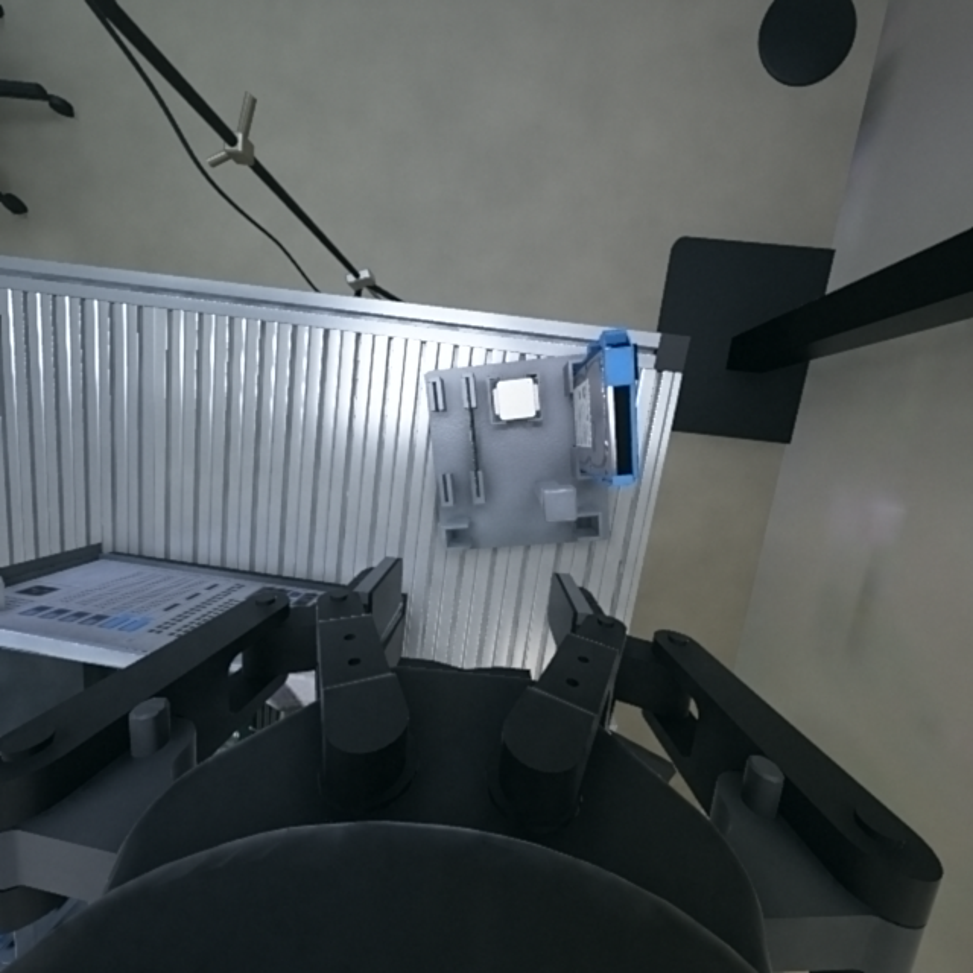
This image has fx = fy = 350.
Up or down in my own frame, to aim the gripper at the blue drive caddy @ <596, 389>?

It's up.

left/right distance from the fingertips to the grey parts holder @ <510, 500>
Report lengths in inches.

Best guess: 1.1 inches to the right.

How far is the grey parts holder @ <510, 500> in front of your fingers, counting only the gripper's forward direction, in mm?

287 millimeters or so.

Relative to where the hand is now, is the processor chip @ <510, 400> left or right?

I'm going with right.

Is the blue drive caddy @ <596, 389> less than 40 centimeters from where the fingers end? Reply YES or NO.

YES

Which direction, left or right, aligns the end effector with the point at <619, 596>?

My answer: right.

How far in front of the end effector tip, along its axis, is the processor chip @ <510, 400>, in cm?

Estimated 27.0 centimeters.

